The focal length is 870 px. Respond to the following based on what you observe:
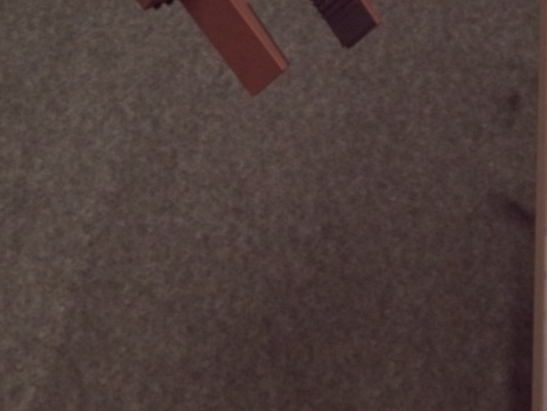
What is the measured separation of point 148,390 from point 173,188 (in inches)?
10.33

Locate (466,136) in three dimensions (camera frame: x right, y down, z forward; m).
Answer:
(0.257, -0.091, 1.147)

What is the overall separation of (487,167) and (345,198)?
192mm

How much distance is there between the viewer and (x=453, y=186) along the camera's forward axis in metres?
1.11

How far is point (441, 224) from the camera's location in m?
1.08

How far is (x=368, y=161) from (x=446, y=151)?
105 mm

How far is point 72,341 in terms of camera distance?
1015 mm

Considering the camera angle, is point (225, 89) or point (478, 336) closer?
point (478, 336)

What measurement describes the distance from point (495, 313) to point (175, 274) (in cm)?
38.0

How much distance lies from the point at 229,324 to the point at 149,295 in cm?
10.2

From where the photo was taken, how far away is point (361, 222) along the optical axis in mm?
1085

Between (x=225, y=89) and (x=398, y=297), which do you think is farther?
(x=225, y=89)

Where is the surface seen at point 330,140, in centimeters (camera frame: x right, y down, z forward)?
(7.5, -8.7, 115.0)

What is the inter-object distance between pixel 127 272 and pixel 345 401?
0.30m

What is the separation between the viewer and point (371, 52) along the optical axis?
1227mm

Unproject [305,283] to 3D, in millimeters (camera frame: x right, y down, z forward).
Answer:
(39, 93, 1044)

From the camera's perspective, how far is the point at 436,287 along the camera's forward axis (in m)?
1.04

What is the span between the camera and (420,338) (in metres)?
1.00

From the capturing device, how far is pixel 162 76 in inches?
47.77

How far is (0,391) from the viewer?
98.8 centimetres
